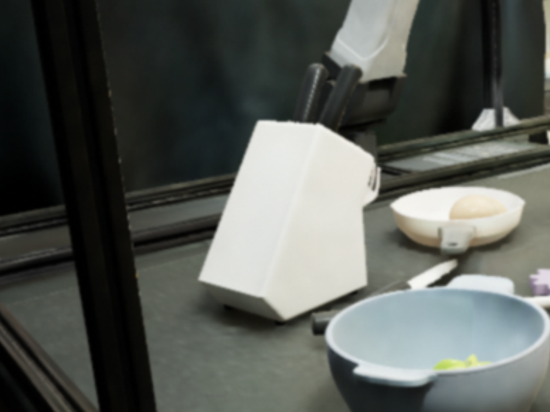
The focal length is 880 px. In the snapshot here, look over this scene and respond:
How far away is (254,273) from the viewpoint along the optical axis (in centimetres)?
62.1

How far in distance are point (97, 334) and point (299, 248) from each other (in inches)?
10.48

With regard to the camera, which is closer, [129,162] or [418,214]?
[418,214]

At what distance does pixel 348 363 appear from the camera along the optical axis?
43.4 centimetres

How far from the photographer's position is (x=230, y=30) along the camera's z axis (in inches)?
43.66

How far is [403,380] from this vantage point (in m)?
0.39

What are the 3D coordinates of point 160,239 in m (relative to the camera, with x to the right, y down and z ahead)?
(-0.107, 0.033, 0.861)

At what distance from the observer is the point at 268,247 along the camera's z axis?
2.036 feet

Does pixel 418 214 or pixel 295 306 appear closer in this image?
pixel 295 306

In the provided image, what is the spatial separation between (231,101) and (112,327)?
2.588 feet

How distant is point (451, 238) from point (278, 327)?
0.513ft

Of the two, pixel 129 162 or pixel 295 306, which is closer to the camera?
pixel 295 306

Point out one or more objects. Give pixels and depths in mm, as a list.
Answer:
- blue-grey pot (476, 404): 410 mm
- white pan (411, 220): 762 mm
- white toy knife block (308, 224): 630 mm

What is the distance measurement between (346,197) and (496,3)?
66.5 cm

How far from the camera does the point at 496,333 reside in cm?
50.3

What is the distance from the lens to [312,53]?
116.9cm

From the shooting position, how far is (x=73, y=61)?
359 mm

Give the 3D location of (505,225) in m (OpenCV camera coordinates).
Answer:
(0.200, 0.017, 0.749)
